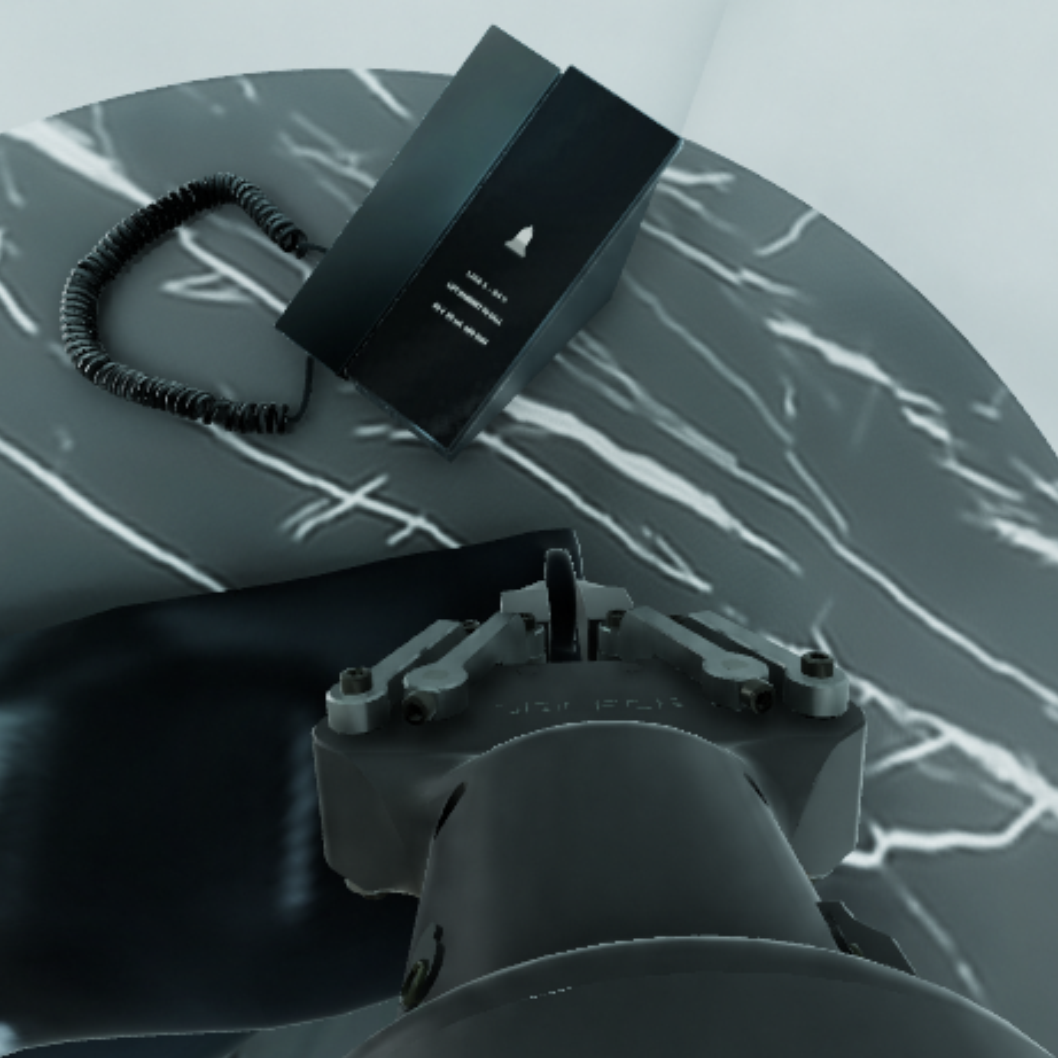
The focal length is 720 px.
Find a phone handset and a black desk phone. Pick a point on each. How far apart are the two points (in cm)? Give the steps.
Phone handset: at (382, 255), depth ≈ 36.7 cm
Black desk phone: at (538, 193), depth ≈ 35.9 cm
Difference across the image ≈ 8.4 cm
Depth difference = 36.7 − 35.9 = 0.8 cm
Distance = √(difference across the image² + depth difference²) = √(8.4² + 0.8²) = 8.4 cm
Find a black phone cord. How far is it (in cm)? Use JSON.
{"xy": [104, 269], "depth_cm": 38.9}
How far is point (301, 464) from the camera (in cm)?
37.5
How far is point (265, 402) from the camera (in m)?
0.372
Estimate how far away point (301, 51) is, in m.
0.681
